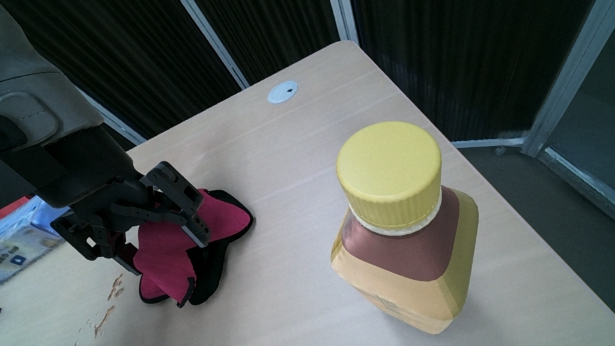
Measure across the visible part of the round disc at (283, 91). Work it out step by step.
True size ≈ 7.0 cm
Opposite edges: (268, 99), (296, 85)
Apparent size = √((296 - 268)² + (99 - 85)²) = 31 px
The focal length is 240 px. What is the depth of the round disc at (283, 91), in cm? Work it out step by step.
Depth = focal length · true size / apparent size = 240 · 7.0 / 31 = 54.2 cm
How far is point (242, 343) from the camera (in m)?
0.26
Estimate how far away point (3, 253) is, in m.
0.49
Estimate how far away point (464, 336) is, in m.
0.20
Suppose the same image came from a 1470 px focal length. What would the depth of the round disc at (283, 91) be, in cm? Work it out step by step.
Depth = focal length · true size / apparent size = 1470 · 7.0 / 31 = 331.9 cm
